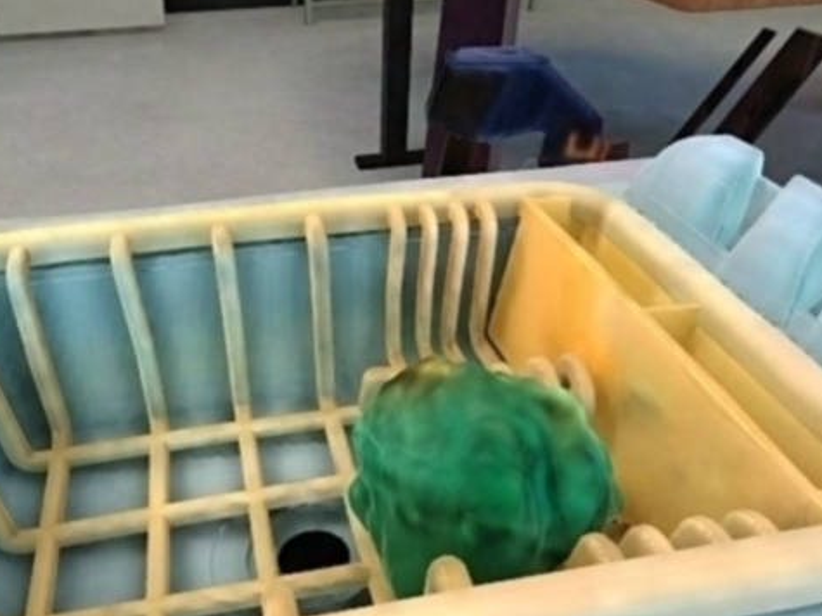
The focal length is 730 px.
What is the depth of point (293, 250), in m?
0.198
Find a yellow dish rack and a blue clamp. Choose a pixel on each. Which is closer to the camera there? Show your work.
Yellow dish rack: at (741, 454), depth ≈ 12.8 cm
Blue clamp: at (506, 78), depth ≈ 36.8 cm
Depths: 12.8 < 36.8
Answer: yellow dish rack
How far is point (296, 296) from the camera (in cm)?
20.5
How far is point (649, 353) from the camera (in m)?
0.151
